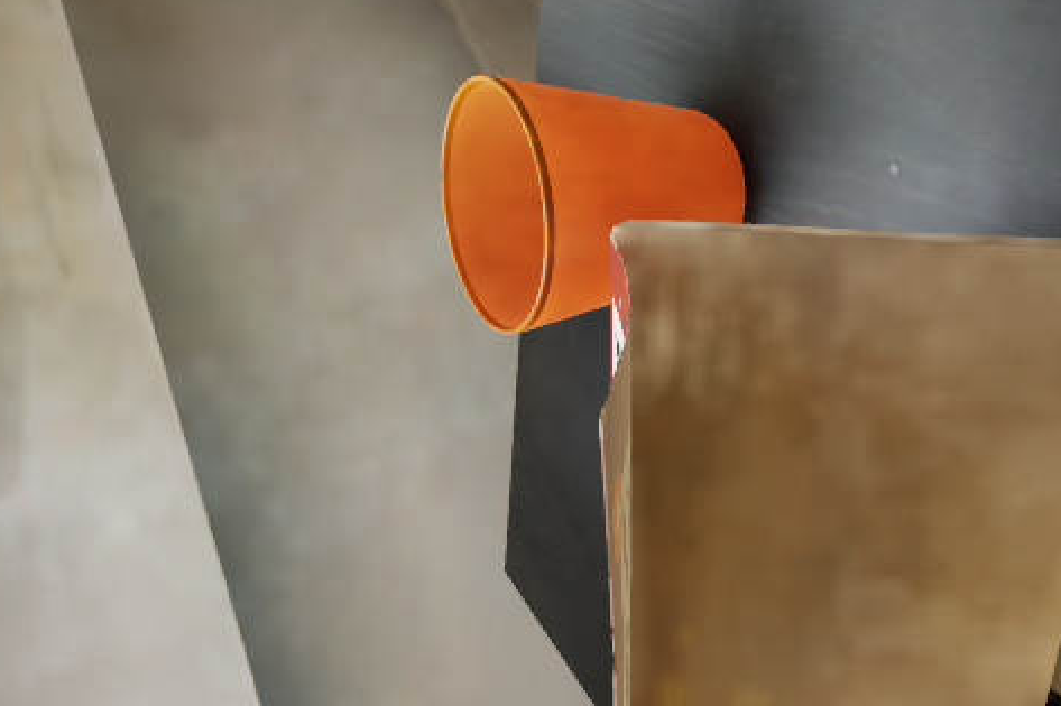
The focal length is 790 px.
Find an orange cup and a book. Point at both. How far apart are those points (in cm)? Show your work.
Orange cup: at (561, 151), depth ≈ 21.8 cm
Book: at (878, 664), depth ≈ 19.3 cm
Offset in the image plane ≈ 15.5 cm
Depth offset = 21.8 - 19.3 = 2.5 cm
Straight-line distance = sqrt(offset in the image plane^2 + depth offset^2) = sqrt(15.5^2 + 2.5^2) = 15.7 cm
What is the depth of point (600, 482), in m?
0.406
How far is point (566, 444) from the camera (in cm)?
42.9
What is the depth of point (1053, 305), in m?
0.150
